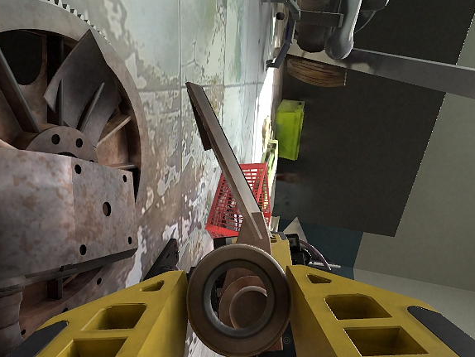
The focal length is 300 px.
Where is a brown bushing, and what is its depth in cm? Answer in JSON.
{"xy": [251, 339], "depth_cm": 7.9}
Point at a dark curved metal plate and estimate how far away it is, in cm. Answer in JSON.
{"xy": [77, 74], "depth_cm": 29.6}
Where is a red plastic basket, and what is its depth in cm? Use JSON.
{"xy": [213, 230], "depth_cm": 87.5}
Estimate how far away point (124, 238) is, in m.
0.359
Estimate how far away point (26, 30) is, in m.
0.255
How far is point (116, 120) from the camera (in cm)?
38.0
